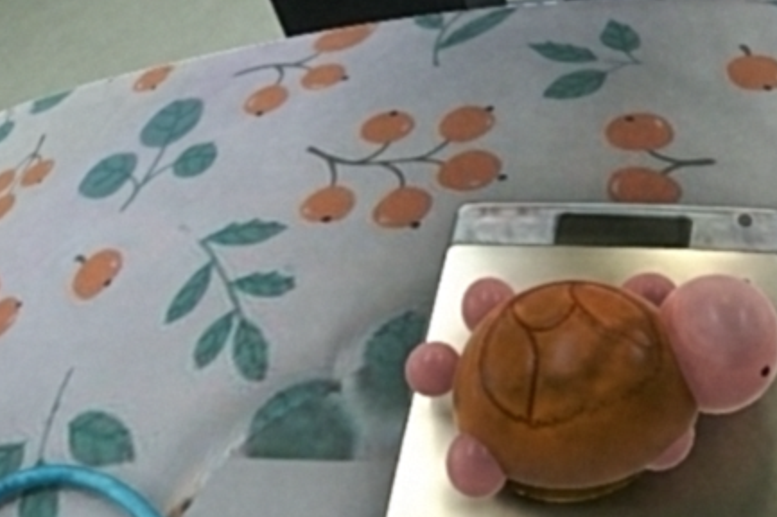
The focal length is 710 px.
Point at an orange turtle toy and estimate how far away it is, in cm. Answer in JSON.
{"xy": [600, 363], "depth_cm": 14.2}
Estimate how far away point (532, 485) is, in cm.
15.4
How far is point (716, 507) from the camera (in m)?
0.151
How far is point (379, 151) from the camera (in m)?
0.260
